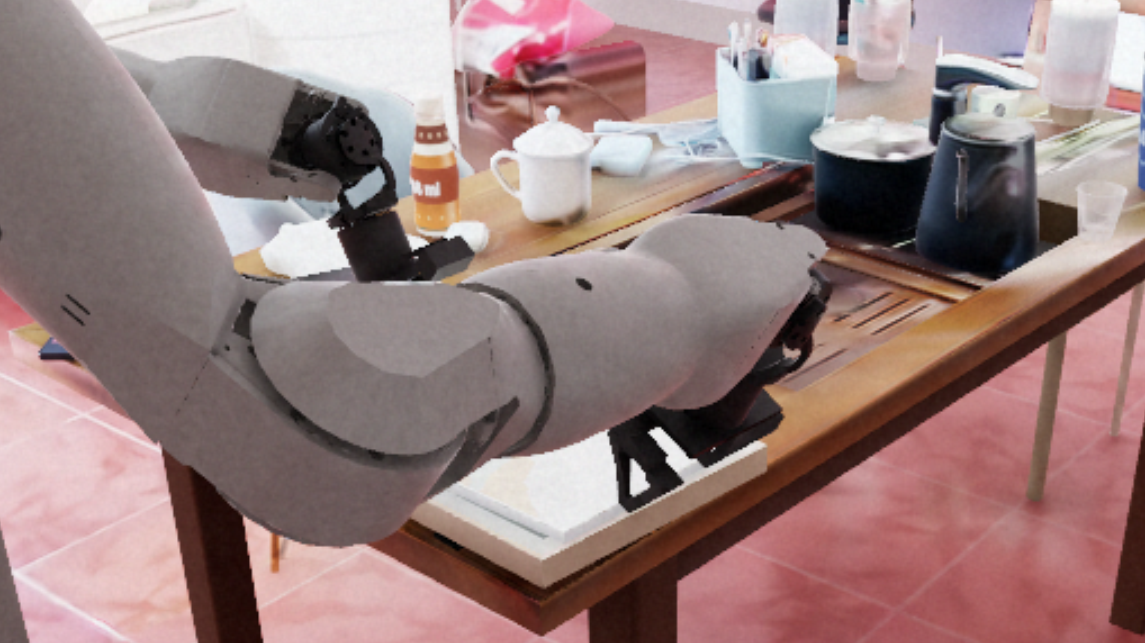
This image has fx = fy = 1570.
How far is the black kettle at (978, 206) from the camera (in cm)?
187.2
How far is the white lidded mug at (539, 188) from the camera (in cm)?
196.7
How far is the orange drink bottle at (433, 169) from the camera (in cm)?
183.8
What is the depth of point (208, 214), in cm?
71.6
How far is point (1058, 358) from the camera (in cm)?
266.4
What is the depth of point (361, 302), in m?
0.71
